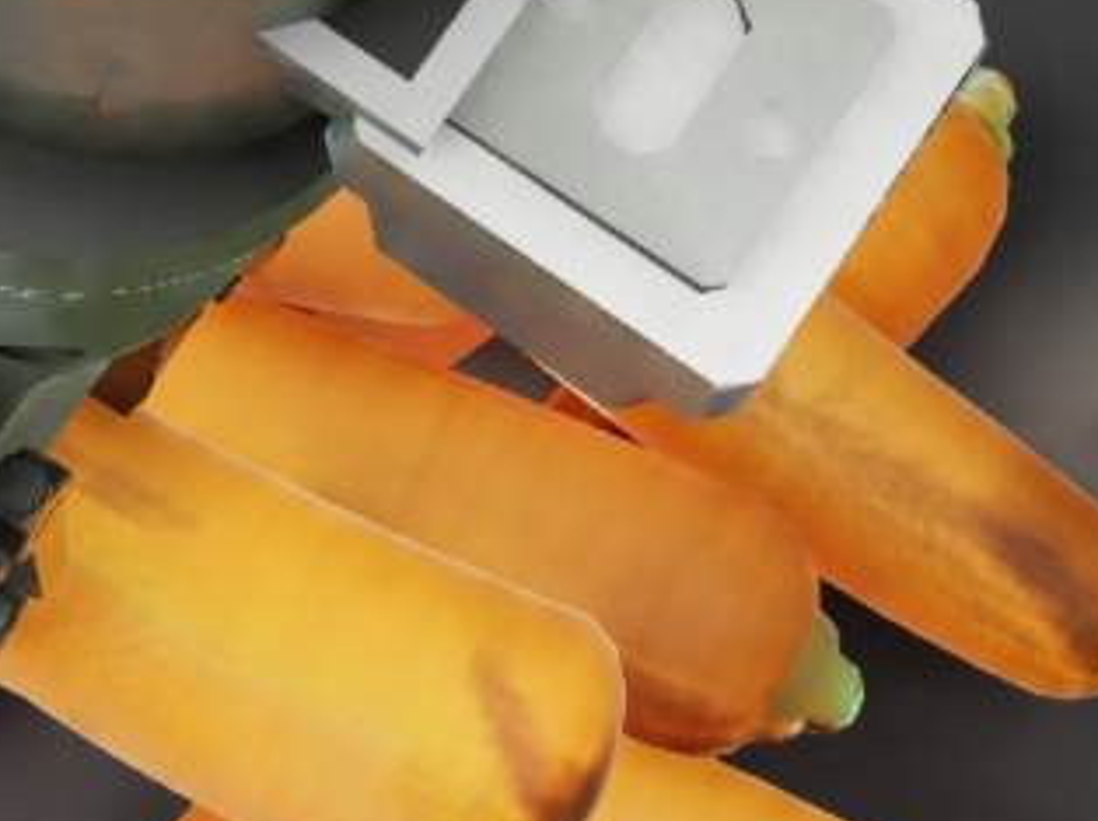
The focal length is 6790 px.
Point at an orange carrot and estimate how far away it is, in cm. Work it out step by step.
Location: (236, 634)
Edges: (234, 820), (371, 524)
Apparent size = √((371 − 234)² + (820 − 524)²) = 326 px
Real size ≈ 3.8 cm
Depth = focal length × real size ÷ apparent size = 6790 × 3.8 ÷ 326 = 79.1 cm
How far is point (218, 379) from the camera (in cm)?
90.4
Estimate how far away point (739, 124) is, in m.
0.561
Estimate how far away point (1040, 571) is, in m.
0.903
